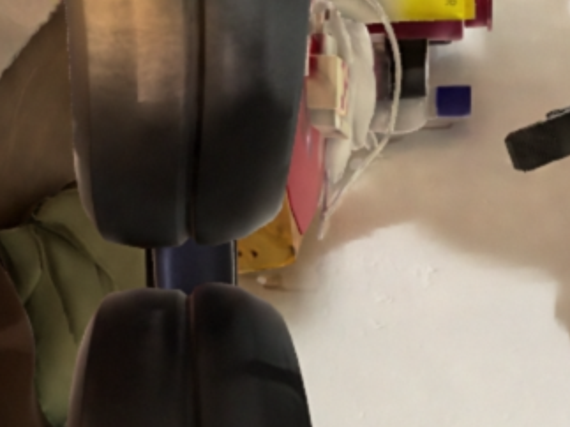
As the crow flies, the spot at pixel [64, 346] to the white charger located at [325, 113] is 11.4 inches.
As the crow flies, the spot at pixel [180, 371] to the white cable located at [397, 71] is 19.7 inches.
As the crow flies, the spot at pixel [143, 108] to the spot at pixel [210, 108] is 0.3 inches.
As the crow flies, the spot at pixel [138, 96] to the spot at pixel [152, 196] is 0.6 inches.
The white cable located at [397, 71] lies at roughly 22.6 inches from the camera.
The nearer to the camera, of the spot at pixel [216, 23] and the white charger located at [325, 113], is the spot at pixel [216, 23].
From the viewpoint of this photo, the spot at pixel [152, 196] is 3.8 inches away.
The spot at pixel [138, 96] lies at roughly 3.4 inches from the camera.
